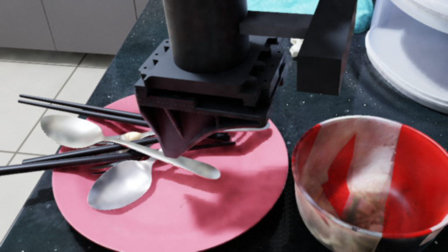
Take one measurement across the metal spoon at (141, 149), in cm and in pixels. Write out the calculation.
True size ≈ 18.1 cm
Edges: (40, 124), (216, 168)
Size in pixels = √((216 − 40)² + (168 − 124)²) = 181 px
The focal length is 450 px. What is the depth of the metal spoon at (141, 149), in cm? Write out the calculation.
Depth = focal length × true size / size in pixels = 450 × 18.1 / 181 = 45.0 cm
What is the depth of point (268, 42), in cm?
34.6
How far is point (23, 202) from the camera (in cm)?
152.6
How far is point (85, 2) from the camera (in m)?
1.889
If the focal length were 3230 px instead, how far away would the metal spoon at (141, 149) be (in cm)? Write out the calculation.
Depth = focal length × true size / size in pixels = 3230 × 18.1 / 181 = 323.0 cm
